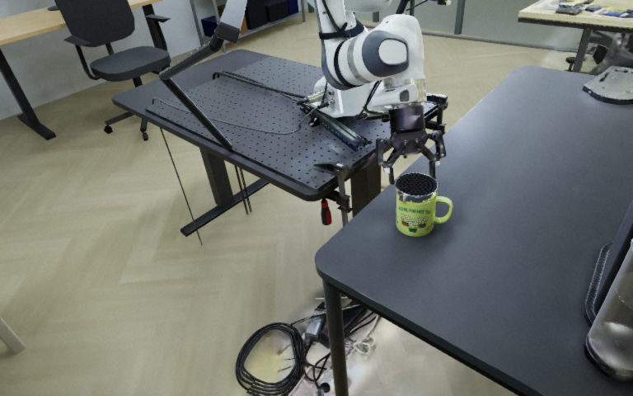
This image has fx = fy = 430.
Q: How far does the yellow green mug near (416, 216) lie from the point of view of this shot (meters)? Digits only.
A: 0.91
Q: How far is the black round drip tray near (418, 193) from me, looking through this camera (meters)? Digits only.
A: 0.89
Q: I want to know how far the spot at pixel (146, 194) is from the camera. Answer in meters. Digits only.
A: 2.48
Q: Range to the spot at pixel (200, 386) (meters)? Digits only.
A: 1.50
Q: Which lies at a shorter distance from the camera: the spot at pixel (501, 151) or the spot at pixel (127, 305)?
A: spot at pixel (501, 151)
